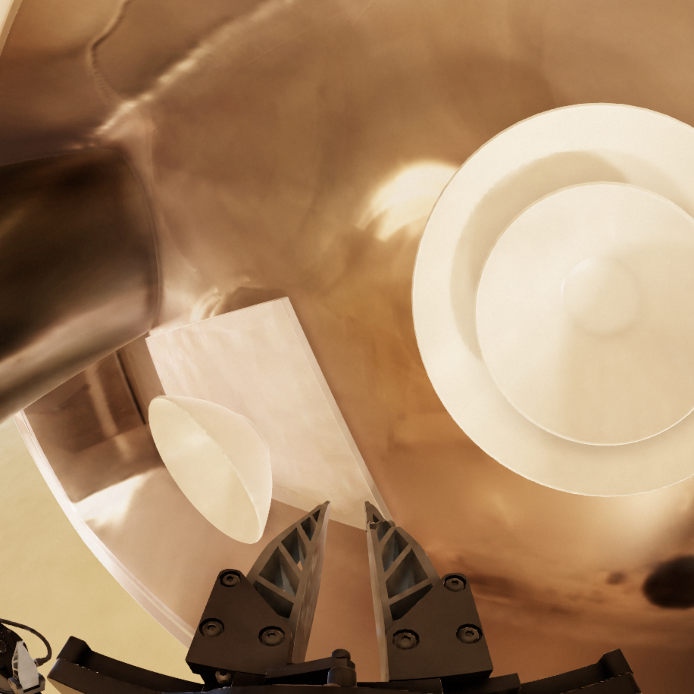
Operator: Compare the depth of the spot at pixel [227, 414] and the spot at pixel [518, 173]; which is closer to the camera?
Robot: The spot at pixel [518, 173]
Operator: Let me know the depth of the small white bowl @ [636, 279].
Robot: Approximately 132 millimetres
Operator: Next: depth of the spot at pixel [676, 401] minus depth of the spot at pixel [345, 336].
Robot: Approximately -157 millimetres
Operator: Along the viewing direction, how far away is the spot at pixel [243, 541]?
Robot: Approximately 336 millimetres
